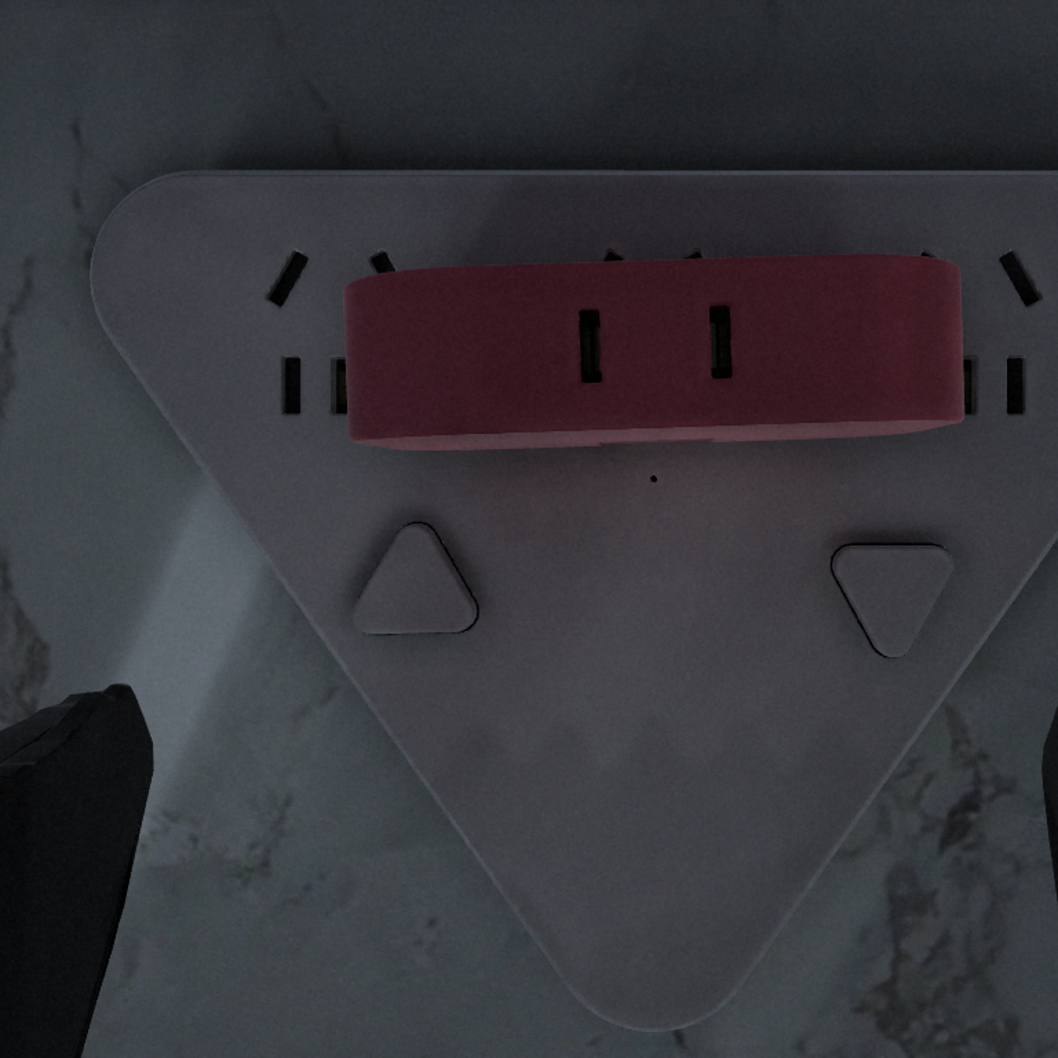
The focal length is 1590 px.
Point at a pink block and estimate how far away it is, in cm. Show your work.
Pixel: (692, 339)
Edge pixels: (345, 361), (962, 342)
Apparent size = √((962 - 345)² + (361 - 342)²) = 617 px
Real size ≈ 6.2 cm
Distance from the camera = focal length × real size / apparent size = 1590 × 6.2 / 617 = 16.0 cm
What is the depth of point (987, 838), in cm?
26.4
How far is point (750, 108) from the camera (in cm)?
23.8
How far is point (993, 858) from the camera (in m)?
0.265
